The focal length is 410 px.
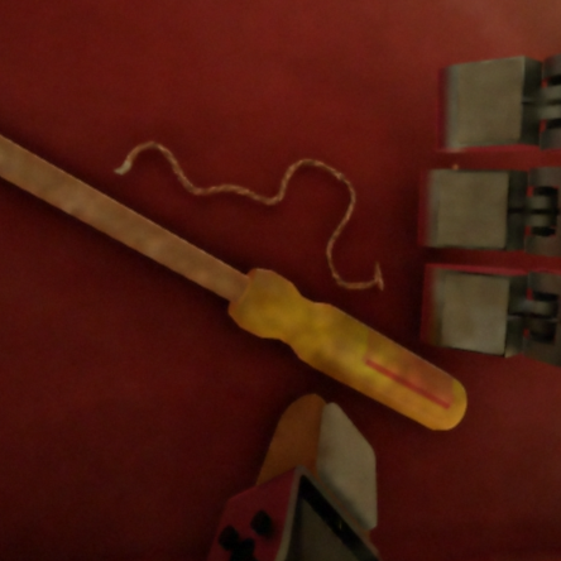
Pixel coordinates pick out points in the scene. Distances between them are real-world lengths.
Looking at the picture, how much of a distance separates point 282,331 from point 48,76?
99 mm

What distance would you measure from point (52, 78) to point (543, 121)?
0.517 feet

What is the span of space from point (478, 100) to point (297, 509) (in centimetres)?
12.9

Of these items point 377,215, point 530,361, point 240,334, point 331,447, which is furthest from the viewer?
point 530,361

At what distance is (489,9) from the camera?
203mm

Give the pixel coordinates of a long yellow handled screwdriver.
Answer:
[399,378]

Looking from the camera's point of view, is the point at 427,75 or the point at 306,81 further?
the point at 427,75

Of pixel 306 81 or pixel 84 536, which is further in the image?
pixel 306 81

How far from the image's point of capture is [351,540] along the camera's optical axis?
0.103 meters

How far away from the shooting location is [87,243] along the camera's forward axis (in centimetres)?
12.0

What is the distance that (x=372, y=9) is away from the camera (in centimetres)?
16.9

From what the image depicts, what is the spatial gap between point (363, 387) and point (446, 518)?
0.069 metres

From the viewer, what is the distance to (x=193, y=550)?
0.124 meters

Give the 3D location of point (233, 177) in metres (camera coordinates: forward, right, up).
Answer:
(0.137, -0.015, 0.036)

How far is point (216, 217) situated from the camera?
0.439 feet

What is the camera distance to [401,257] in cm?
16.1

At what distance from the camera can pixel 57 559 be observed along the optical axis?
11.3cm

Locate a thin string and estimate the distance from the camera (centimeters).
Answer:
(167, 152), 12.7 centimeters

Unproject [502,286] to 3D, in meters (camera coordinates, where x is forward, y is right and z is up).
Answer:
(0.131, 0.076, -0.001)
